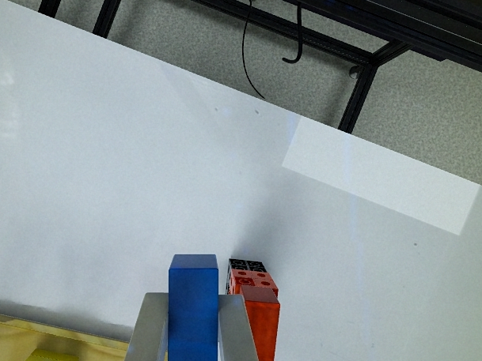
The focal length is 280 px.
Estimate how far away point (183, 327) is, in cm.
15.8
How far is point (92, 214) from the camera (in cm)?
32.6
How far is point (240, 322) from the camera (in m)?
0.15
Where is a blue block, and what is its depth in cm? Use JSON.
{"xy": [195, 313], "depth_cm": 15.8}
